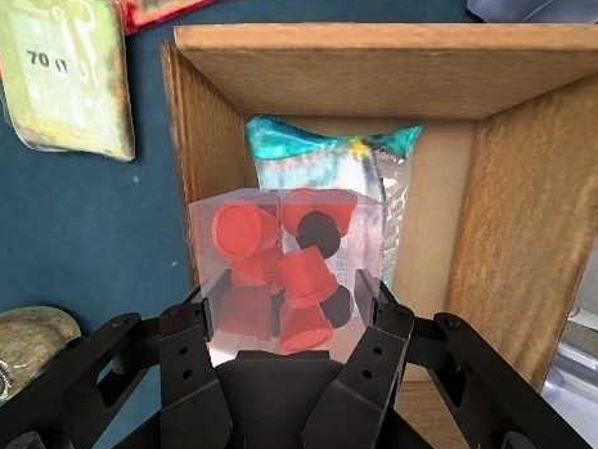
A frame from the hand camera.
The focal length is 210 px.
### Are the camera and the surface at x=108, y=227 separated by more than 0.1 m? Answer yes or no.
yes

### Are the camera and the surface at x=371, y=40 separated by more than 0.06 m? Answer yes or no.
yes

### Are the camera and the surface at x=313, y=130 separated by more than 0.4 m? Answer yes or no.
no

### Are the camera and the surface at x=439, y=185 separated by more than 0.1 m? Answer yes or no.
yes

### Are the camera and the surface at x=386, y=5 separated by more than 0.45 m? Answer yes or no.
no

